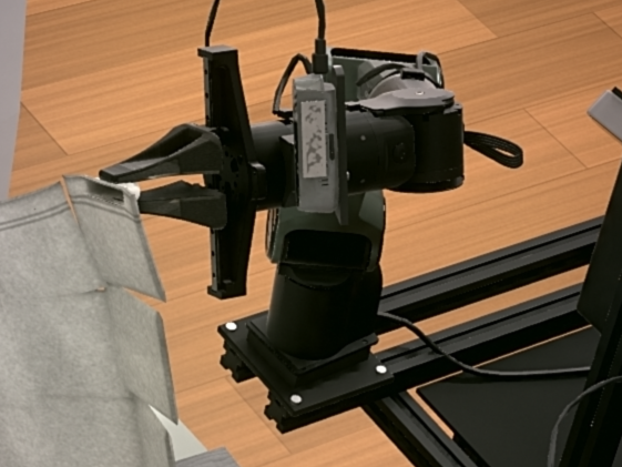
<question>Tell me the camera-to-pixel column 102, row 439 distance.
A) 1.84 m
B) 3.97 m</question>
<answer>A</answer>
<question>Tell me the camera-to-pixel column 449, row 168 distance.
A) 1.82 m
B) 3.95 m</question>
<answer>A</answer>
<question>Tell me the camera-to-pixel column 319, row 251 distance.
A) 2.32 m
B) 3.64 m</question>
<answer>A</answer>
